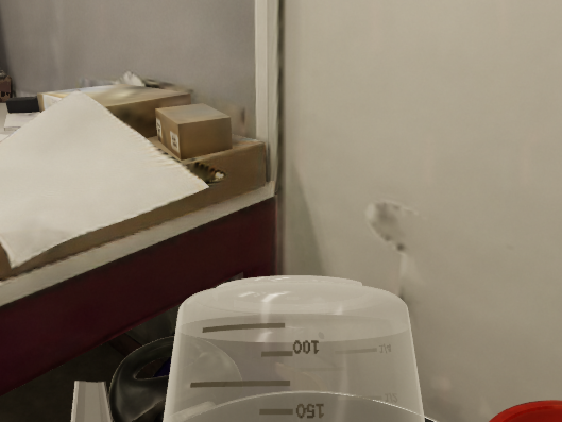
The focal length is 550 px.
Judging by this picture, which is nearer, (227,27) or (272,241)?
(227,27)

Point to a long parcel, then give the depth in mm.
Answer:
(43, 197), 649 mm

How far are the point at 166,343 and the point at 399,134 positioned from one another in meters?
0.562

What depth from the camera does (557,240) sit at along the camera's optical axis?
27.97 inches

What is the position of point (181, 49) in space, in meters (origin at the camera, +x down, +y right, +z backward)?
(-0.305, -0.188, -1.024)

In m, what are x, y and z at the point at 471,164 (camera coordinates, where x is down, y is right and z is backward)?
(-0.065, 0.264, -0.758)

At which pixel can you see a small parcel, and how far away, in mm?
(204, 122), 825 mm

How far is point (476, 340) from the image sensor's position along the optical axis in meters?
0.837

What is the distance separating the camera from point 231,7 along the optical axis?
0.908 meters

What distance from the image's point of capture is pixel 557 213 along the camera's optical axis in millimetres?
700

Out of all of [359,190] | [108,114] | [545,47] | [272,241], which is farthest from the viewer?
[272,241]

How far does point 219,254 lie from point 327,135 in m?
0.270

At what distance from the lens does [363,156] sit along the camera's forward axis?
0.877 meters

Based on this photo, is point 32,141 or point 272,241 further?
point 272,241

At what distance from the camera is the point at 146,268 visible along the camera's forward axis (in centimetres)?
80.5

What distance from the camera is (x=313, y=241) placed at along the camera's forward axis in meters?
1.009

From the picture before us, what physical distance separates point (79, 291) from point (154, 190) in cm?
17.1

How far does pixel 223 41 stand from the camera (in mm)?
943

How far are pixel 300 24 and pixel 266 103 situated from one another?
0.138 m
